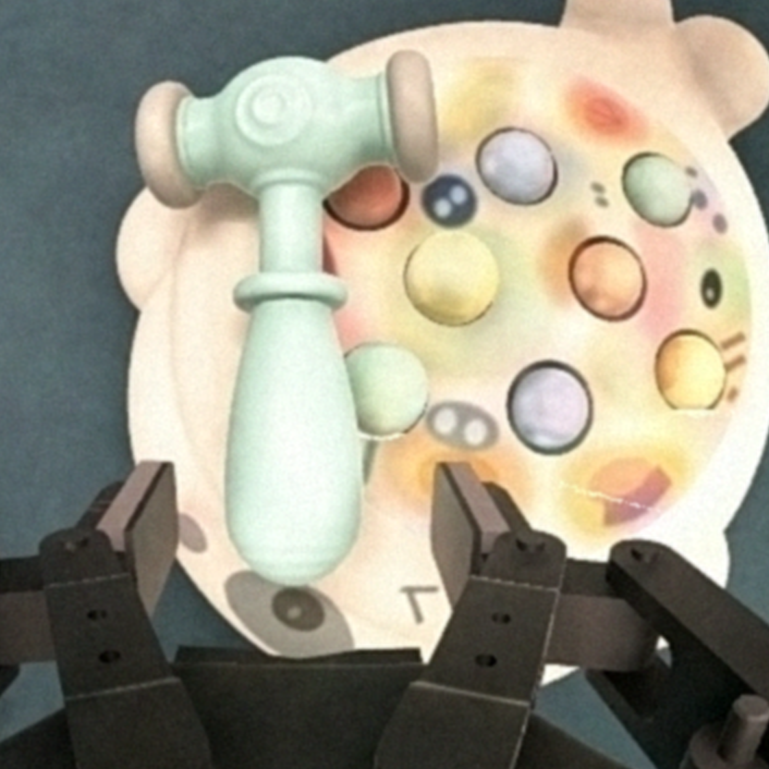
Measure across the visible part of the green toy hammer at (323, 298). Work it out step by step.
Physical size ≈ 9.8 cm
Edge pixels: (272, 59), (363, 481)
Size in the image = sqrt((363 - 272)^2 + (481 - 59)^2) = 432 px
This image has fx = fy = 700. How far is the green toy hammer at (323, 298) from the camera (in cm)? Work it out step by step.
Distance from the camera = focal length * physical size / size in the image = 700 * 9.8 / 432 = 15.9 cm
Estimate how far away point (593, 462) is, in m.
0.169
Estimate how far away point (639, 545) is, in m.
0.099
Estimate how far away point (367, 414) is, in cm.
16.3
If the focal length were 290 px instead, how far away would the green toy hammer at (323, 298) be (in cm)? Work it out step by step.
Distance from the camera = focal length * physical size / size in the image = 290 * 9.8 / 432 = 6.6 cm
